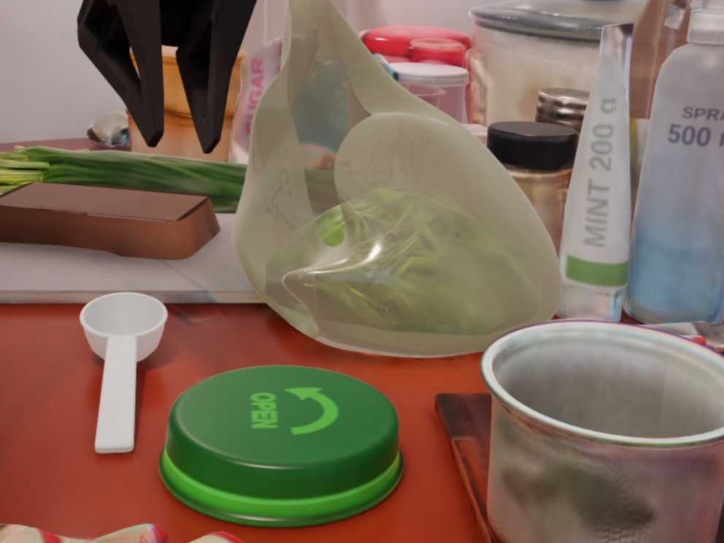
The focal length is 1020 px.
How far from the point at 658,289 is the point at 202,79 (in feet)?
1.043

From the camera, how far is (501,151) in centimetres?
70.3

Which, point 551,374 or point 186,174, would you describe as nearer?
point 551,374

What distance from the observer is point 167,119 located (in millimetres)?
1008

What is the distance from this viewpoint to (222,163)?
0.877 metres

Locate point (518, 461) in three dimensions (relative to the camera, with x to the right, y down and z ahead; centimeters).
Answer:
(5.5, 6.7, 35.7)

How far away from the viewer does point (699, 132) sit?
0.606 m

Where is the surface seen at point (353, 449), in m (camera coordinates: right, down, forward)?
(-0.003, 0.074, 0.422)

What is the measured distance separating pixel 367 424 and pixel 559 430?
12.8cm

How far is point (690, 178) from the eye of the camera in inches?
24.20

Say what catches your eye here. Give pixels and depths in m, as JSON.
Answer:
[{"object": "green screw lid", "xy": [258, 477], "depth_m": 0.406}, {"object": "light blue bottle", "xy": [671, 242], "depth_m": 0.628}, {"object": "white plastic scoop", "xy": [129, 323], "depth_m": 0.579}, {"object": "round container", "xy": [654, 410], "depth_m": 0.410}, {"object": "brown block", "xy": [43, 213], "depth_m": 0.719}]

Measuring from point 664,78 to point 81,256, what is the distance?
1.327 ft

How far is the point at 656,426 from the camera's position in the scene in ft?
1.349

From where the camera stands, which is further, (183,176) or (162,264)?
(183,176)

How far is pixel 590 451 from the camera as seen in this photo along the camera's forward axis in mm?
334

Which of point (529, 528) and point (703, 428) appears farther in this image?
point (703, 428)

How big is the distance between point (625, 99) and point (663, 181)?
0.056 metres

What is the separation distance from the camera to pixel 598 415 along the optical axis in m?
0.421
